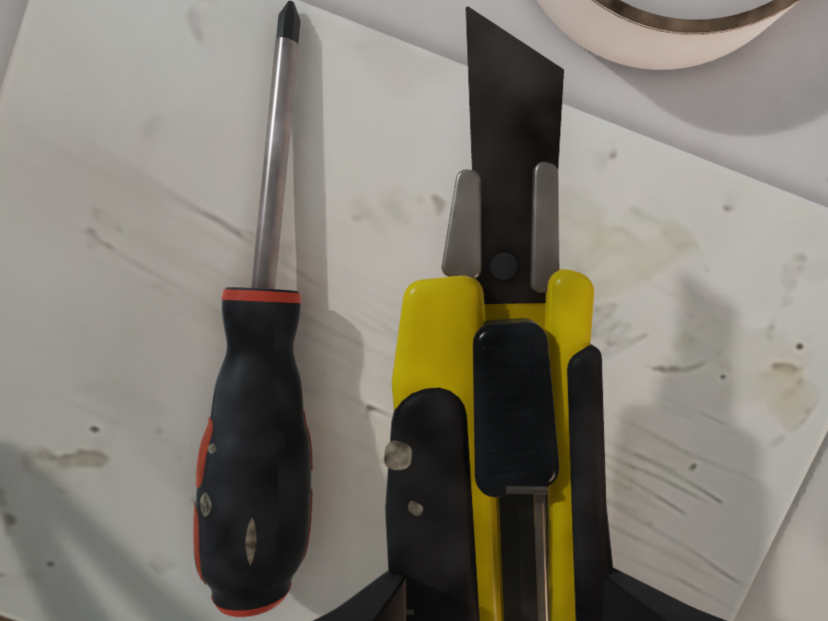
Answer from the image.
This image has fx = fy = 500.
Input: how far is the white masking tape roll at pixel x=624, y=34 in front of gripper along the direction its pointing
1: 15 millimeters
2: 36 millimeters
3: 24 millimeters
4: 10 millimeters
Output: 2: 36 millimeters
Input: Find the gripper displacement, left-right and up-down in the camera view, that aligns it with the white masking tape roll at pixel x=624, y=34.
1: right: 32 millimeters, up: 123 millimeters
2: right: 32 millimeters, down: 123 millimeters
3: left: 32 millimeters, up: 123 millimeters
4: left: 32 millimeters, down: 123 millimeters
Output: 1: right: 32 millimeters, up: 123 millimeters
